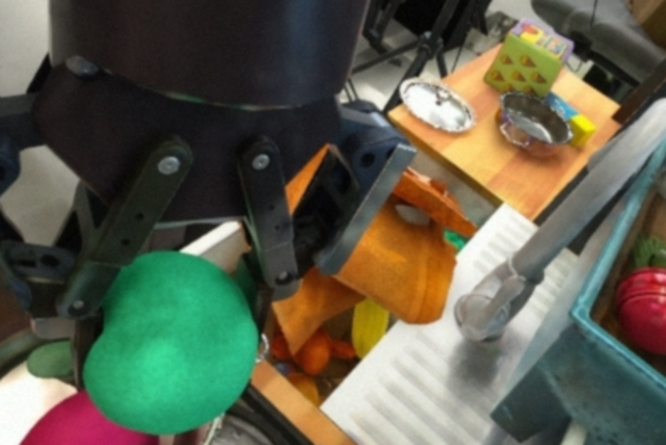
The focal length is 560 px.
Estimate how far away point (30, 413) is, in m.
0.280
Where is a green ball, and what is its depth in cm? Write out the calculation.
Position in the image: (142, 358)
Endpoints: (150, 433), (199, 257)
Size in pixels = √((199 − 150)² + (433 − 257)²) = 183 px
True size ≈ 6.1 cm
Distance from the camera = focal length × true size / size in pixels = 560 × 6.1 / 183 = 18.7 cm
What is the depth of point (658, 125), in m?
0.341
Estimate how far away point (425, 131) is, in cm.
63.9
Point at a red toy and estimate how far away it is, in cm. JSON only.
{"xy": [654, 315], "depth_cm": 31.5}
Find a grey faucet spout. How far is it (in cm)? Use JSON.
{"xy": [662, 117], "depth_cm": 34.4}
